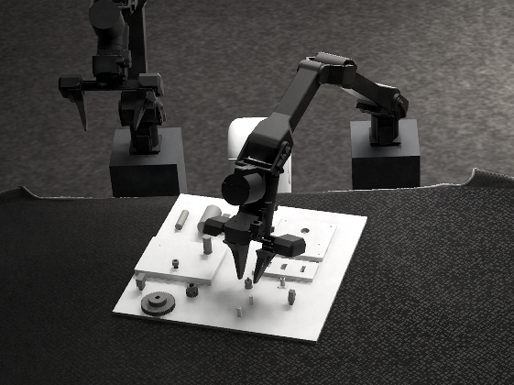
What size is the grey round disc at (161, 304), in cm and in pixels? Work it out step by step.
Physical span ≈ 6.3 cm
Opposite edges: (141, 304), (175, 304)
Span in the image = 175 - 141 = 34 px
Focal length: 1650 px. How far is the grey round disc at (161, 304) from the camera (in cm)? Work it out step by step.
Distance from the camera = focal length * physical span / span in the image = 1650 * 6.3 / 34 = 305.7 cm
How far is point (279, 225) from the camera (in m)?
3.16
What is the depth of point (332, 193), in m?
3.27
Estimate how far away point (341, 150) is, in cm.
483.5
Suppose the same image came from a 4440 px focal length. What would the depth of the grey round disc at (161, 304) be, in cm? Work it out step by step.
Distance from the camera = focal length * physical span / span in the image = 4440 * 6.3 / 34 = 822.7 cm
